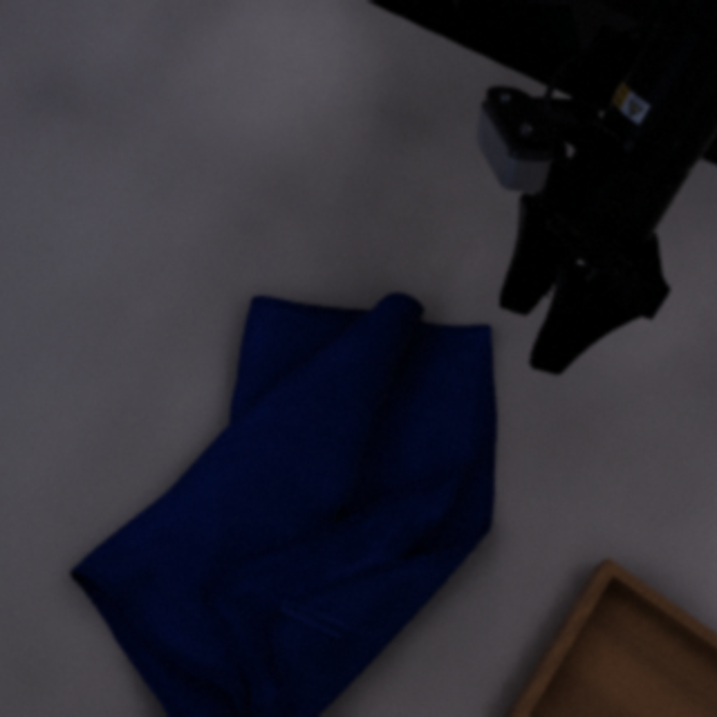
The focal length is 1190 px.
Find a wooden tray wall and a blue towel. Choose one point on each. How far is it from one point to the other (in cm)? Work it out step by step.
Wooden tray wall: at (697, 630), depth ≈ 74.2 cm
Blue towel: at (308, 529), depth ≈ 73.3 cm
Gap across the image ≈ 25.0 cm
Depth gap = 74.2 - 73.3 = 0.9 cm
Total distance = √(gap across the image² + depth gap²) = √(25.0² + 0.9²) = 25.0 cm
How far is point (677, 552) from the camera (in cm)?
78.5
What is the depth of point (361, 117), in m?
0.872
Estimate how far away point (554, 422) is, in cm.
80.7
